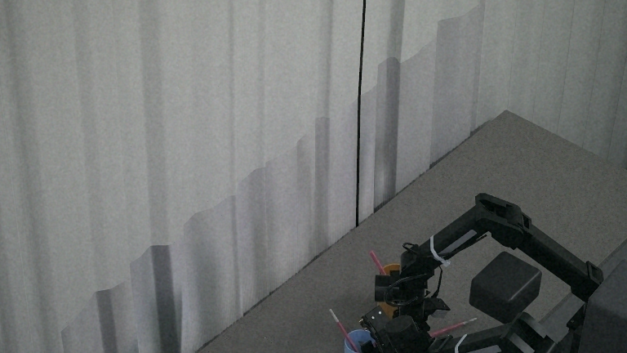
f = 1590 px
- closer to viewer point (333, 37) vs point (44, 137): point (44, 137)
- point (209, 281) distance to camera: 3.78 m
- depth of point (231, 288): 3.86 m
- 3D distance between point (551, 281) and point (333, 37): 0.86 m
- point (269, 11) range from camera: 3.49 m
